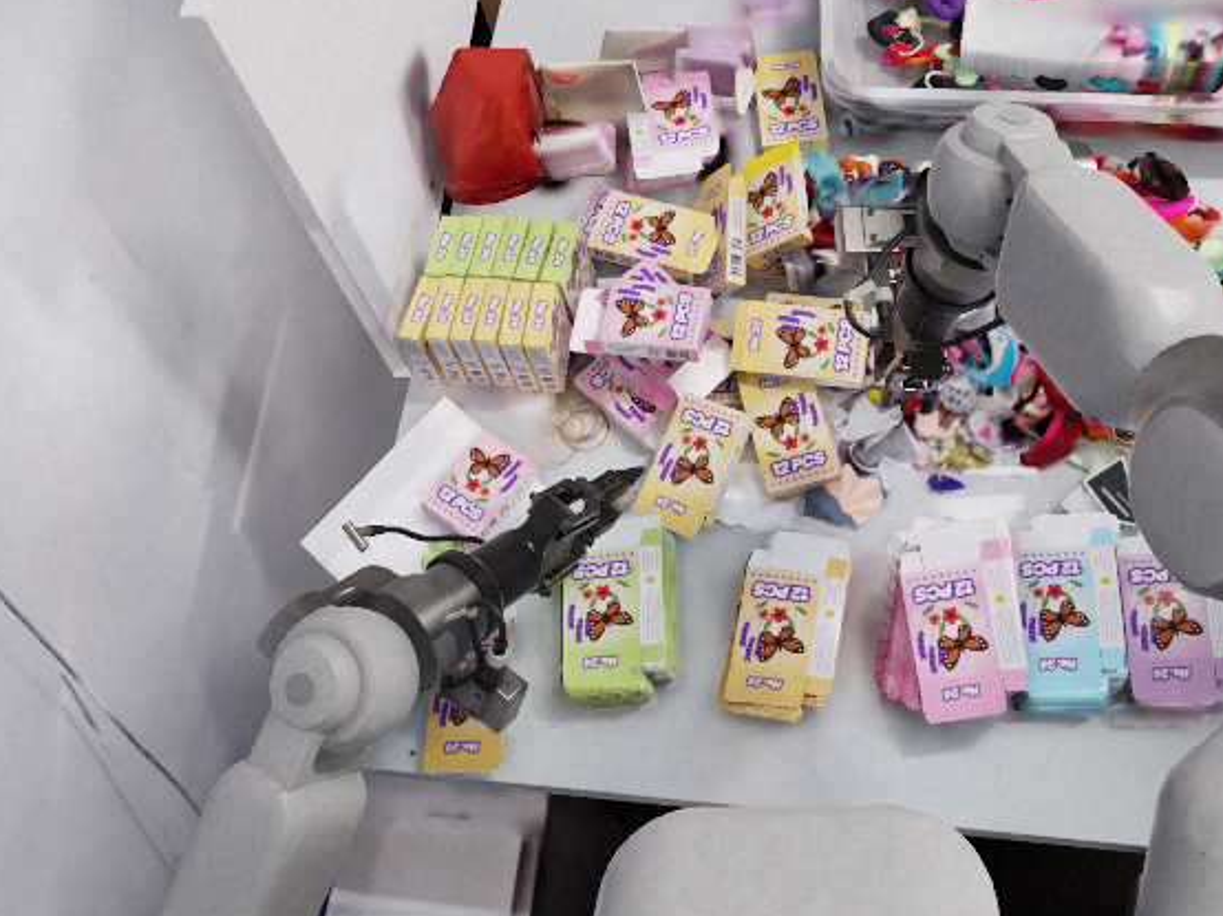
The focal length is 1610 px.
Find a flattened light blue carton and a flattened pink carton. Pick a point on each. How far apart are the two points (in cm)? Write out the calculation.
Flattened light blue carton: pixel (1049, 605), depth ≈ 130.0 cm
Flattened pink carton: pixel (954, 669), depth ≈ 127.4 cm
Difference across the image ≈ 9.3 cm
Depth difference = 130.0 − 127.4 = 2.6 cm
Straight-line distance = √(difference across the image² + depth difference²) = √(9.3² + 2.6²) = 9.7 cm
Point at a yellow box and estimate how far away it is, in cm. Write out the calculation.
Position in the image: (705, 444)
Edge pixels: (667, 529), (721, 404)
Span in the image = √((721 − 667)² + (529 − 404)²) = 136 px
True span ≈ 12.0 cm
Depth = focal length × true span / span in the image = 1610 × 12.0 / 136 = 142.1 cm
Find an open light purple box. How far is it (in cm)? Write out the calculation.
Position in the image: (670, 336)
Edge pixels: (638, 357), (645, 280)
Span in the image = √((645 − 638)² + (357 − 280)²) = 77 px
True span ≈ 7.1 cm
Depth = focal length × true span / span in the image = 1610 × 7.1 / 77 = 148.5 cm
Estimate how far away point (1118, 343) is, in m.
0.866
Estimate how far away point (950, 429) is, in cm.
143.8
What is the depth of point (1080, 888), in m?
1.935
